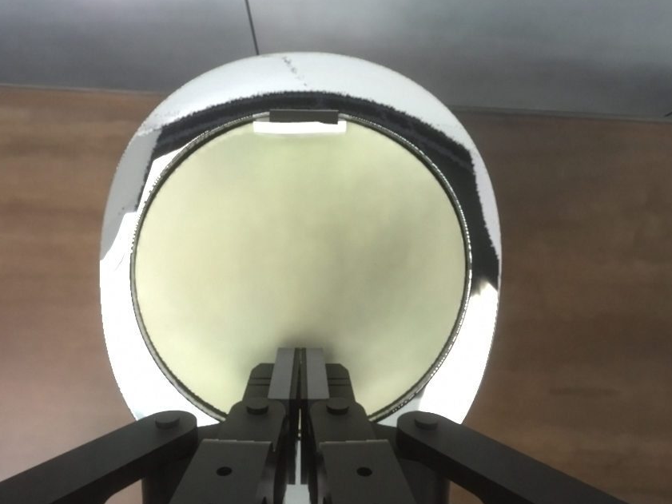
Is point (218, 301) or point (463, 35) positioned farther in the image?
point (463, 35)

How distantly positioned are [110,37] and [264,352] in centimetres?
38.8

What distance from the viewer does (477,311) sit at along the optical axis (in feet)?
0.51

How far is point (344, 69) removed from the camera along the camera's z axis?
0.458 ft

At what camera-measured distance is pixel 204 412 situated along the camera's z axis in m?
0.15

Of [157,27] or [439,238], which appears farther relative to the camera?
[157,27]

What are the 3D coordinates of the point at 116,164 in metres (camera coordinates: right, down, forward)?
(-0.133, -0.053, 0.301)

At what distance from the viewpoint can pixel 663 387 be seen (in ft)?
1.01

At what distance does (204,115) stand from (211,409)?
3.51 inches

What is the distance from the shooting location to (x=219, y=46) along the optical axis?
446 millimetres

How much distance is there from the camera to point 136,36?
1.398 ft

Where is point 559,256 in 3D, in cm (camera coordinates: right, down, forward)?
(13.5, 0.3, 31.1)

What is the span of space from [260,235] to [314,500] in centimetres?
7.2

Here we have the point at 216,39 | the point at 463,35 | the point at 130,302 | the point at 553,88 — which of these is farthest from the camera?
the point at 553,88

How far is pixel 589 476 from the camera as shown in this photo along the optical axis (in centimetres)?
30.1

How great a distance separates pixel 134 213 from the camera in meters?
0.14

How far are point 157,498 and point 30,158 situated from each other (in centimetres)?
27.1

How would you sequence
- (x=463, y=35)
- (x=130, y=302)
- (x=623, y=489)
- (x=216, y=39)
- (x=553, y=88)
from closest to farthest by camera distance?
(x=130, y=302), (x=623, y=489), (x=463, y=35), (x=216, y=39), (x=553, y=88)

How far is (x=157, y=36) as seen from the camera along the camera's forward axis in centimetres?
42.7

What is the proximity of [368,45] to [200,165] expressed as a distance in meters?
0.33

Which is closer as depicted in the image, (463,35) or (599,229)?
(599,229)

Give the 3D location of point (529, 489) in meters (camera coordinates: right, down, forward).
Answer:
(0.032, 0.039, 0.085)

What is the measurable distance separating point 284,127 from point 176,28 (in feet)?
1.10
